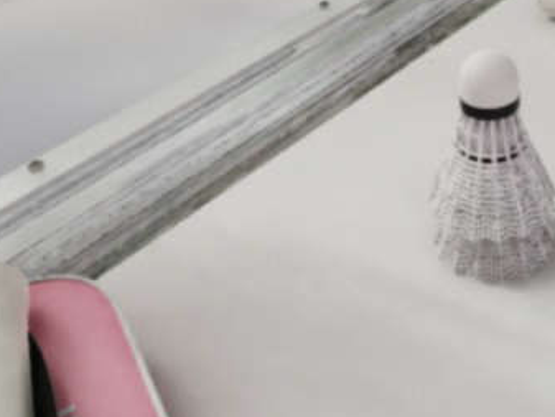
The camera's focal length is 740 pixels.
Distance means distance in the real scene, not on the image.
The distance of point [425, 145] from point [466, 129] is about 123 millimetres.
The actual distance between point [320, 248] and point [506, 132] is close to 121 millimetres.
Relative to the camera, point [320, 360] sits at a depth of 330 millimetres.
